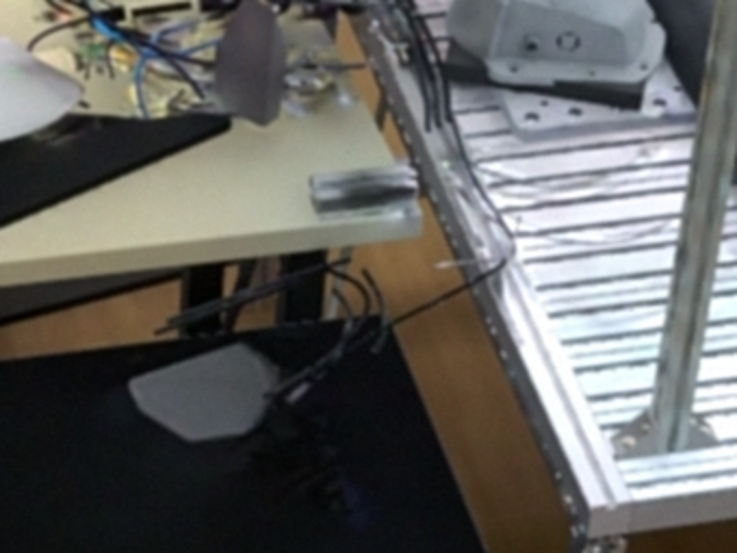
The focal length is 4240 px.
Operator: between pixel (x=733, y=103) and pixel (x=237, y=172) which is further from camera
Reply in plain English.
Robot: Pixel (x=237, y=172) is further away.
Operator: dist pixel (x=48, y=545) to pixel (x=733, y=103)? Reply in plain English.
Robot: Around 2.6 feet, point to point.
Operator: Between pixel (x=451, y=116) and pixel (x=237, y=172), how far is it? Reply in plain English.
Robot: The distance is about 0.7 feet.
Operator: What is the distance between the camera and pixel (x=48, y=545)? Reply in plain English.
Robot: I'd estimate 12.9 feet.
